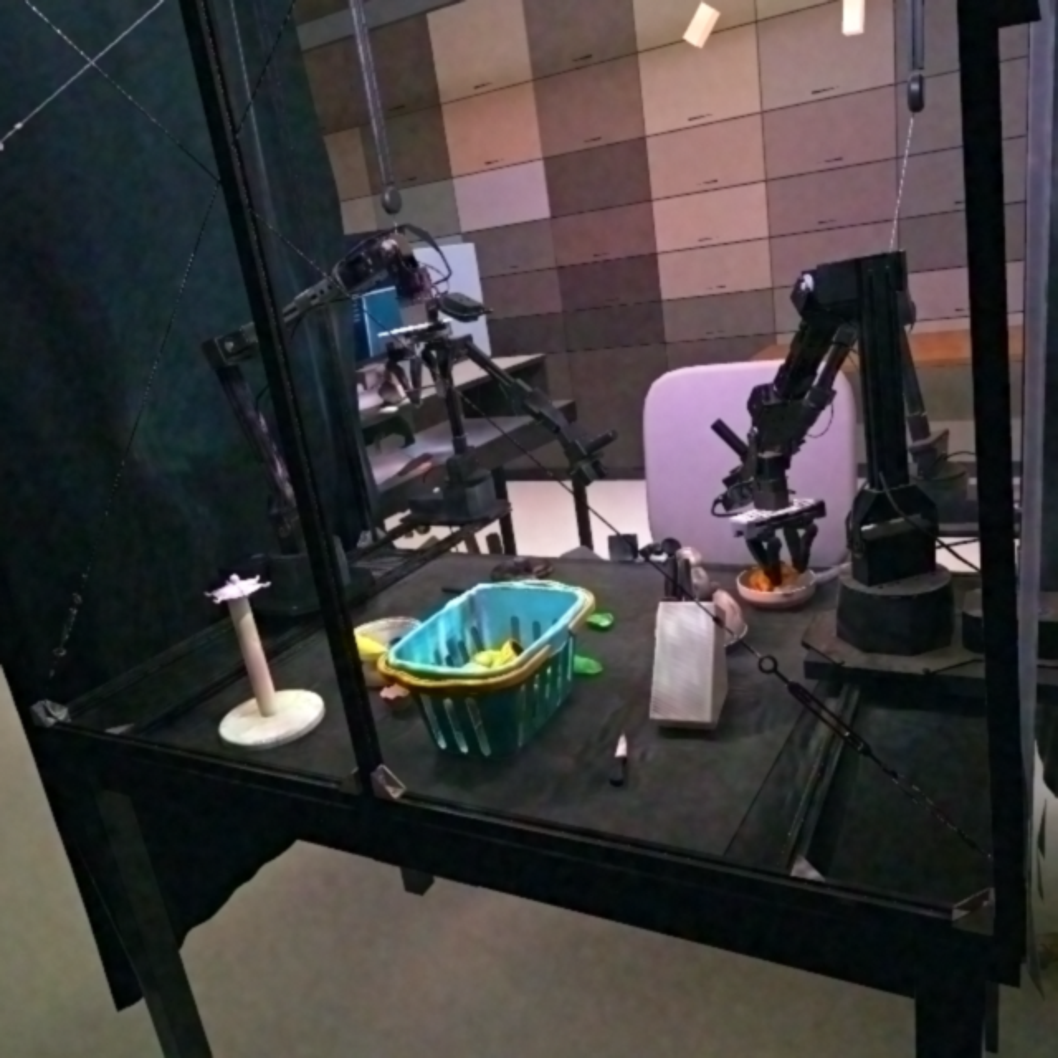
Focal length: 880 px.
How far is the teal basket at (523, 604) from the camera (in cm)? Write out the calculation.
Actual size ≈ 26.2 cm
Opposite edges: (423, 723), (588, 592)
Apparent size = √((588 − 423)² + (723 − 592)²) = 211 px
Distance from the camera = focal length × actual size ÷ apparent size = 880 × 26.2 ÷ 211 = 109.3 cm
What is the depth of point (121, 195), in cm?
136.0
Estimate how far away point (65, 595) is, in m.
1.288
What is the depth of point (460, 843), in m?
0.896
